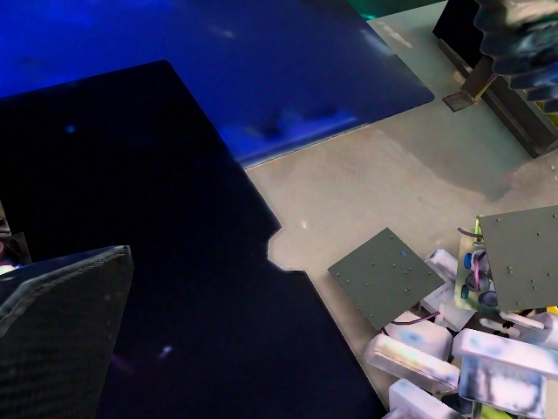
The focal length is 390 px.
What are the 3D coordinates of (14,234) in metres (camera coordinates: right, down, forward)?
(-0.157, 0.015, 0.229)

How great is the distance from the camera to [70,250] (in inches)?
8.97

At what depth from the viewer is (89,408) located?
58mm

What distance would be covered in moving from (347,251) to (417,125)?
0.134m

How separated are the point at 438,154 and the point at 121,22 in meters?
0.288

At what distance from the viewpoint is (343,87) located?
325 mm

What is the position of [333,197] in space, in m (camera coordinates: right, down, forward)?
(0.038, -0.008, 0.271)

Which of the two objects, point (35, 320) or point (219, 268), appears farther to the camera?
point (219, 268)

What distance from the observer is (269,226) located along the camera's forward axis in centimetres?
25.1

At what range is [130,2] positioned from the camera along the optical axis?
347 millimetres

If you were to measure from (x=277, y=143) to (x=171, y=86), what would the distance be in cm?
9.6

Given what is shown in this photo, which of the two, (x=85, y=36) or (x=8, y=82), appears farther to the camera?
(x=85, y=36)

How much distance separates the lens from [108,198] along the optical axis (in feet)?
0.812

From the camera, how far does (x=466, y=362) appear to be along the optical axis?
0.189 m

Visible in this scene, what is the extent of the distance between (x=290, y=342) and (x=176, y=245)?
0.090 meters

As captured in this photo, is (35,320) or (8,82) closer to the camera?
(35,320)

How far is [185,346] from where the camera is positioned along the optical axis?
0.687 feet
